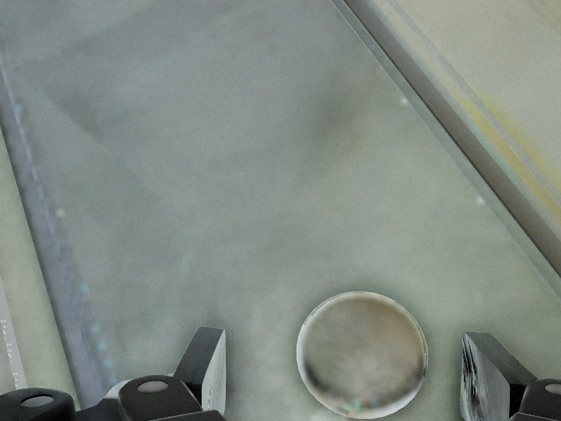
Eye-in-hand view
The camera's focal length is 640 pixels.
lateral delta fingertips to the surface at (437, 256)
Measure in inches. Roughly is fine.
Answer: Approximately 1 in to the right.
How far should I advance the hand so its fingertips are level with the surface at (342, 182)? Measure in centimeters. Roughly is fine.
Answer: Roughly 4 cm.
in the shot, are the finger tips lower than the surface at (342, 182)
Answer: Yes.
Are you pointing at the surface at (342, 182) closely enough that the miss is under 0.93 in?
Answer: No
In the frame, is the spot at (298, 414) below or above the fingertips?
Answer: In the frame, the spot at (298, 414) is below the fingertips.
